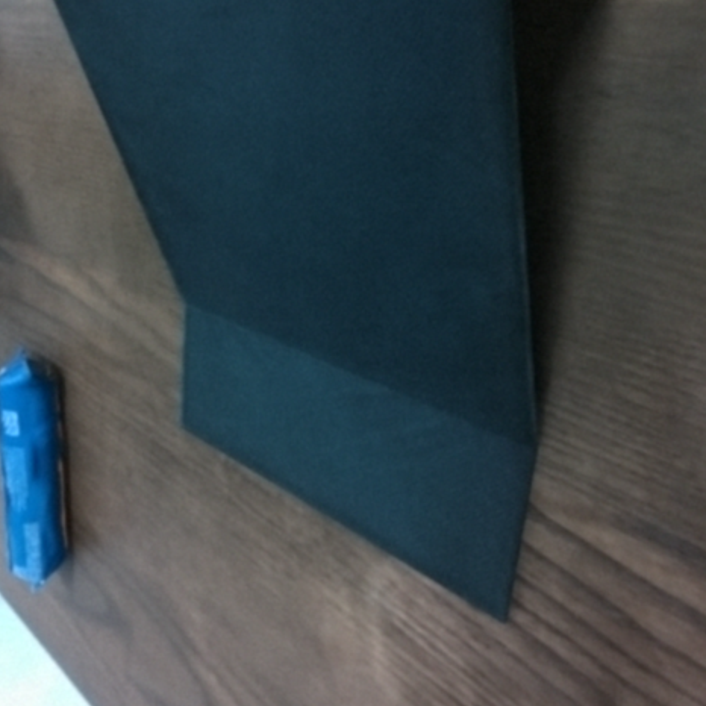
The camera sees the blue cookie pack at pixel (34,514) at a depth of 46.8 cm.
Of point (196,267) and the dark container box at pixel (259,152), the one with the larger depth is point (196,267).
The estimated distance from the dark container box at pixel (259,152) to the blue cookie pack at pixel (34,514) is 35.8 cm.
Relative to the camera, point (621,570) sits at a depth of 22.5 cm.
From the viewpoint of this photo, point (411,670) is 30.0 cm away.
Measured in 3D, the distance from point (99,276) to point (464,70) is 31.1 cm.
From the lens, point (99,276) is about 40.0 cm away.
